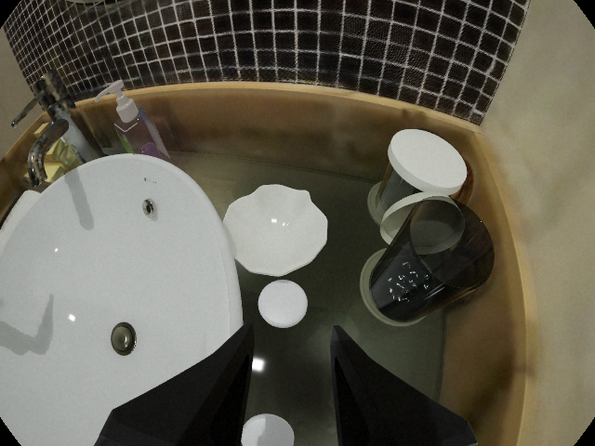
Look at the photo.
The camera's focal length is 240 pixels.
Prompt: Along the viewing direction, how far away is the chrome tap at pixel 69,125?
Response: Close to 9 inches.

Prompt: the white scalloped dish at pixel 297,228 vs the dark glass tumbler at pixel 417,262, which is further away
Response: I'd go with the white scalloped dish.

Prompt: What's the camera depth reading for the soap pump bottle at pixel 131,135?
Response: Somewhere near 9 inches.

Prompt: Which of the coaster at pixel 363,279 and the point at 169,235 is the camera farther from?
Response: The point at 169,235 is further away.

Prompt: How far is it from the soap pump bottle at pixel 131,135 over to the coaster at pixel 363,279?
Response: 12 inches

